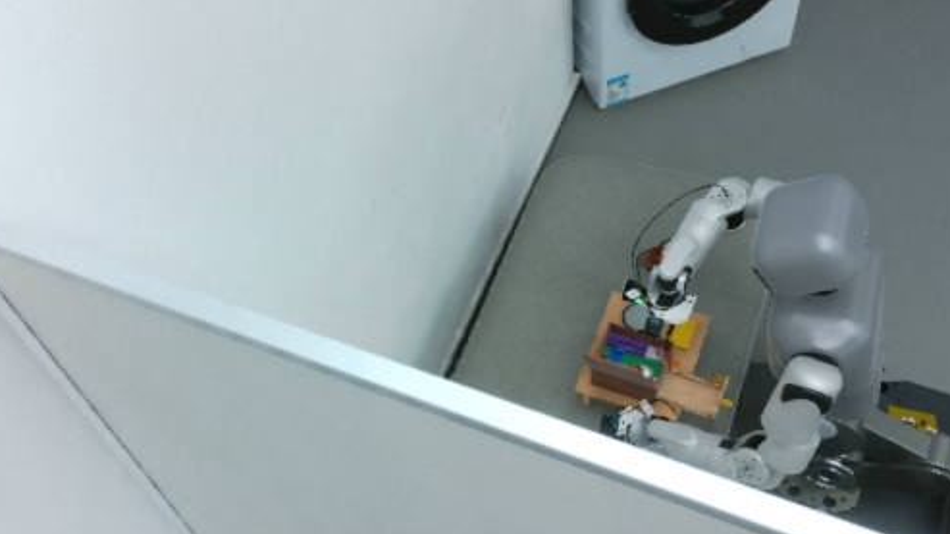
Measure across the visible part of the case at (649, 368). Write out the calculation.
True size ≈ 25.7 cm
Opposite edges: (595, 350), (722, 393)
Apparent size = sqrt((722 - 595)^2 + (393 - 350)^2) = 134 px
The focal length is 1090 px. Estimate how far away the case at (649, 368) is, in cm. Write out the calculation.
Distance from the camera = focal length * true size / apparent size = 1090 * 25.7 / 134 = 209.1 cm
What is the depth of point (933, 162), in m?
2.87
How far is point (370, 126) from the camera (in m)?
1.92
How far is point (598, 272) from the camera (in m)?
2.41
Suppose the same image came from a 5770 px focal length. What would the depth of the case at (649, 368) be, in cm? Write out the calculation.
Distance from the camera = focal length * true size / apparent size = 5770 * 25.7 / 134 = 1106.6 cm
